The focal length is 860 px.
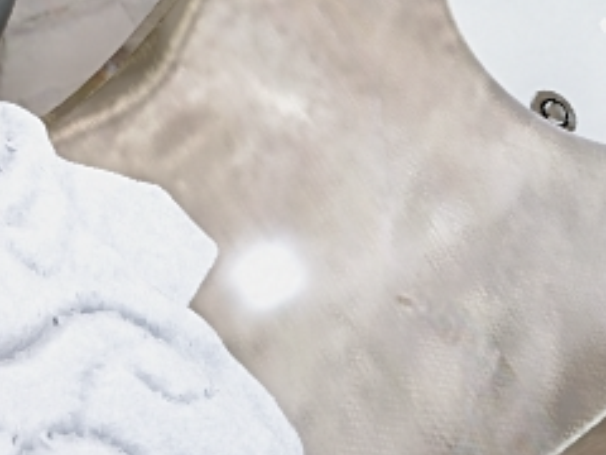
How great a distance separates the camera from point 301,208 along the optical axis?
704 millimetres

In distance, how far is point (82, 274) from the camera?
556 millimetres

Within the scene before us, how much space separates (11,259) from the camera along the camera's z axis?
20.37 inches

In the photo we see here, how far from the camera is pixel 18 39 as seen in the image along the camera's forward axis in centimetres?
152.4

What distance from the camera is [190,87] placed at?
2.274ft

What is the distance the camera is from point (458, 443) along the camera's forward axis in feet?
2.28

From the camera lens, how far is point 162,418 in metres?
0.55

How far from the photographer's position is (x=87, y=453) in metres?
0.51

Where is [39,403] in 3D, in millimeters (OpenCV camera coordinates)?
(-160, 108, 506)

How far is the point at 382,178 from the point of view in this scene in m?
0.76

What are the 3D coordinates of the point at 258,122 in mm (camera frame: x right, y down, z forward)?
(-40, -83, 714)

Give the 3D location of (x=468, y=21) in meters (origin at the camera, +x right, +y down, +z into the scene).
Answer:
(0.169, -0.230, 1.087)
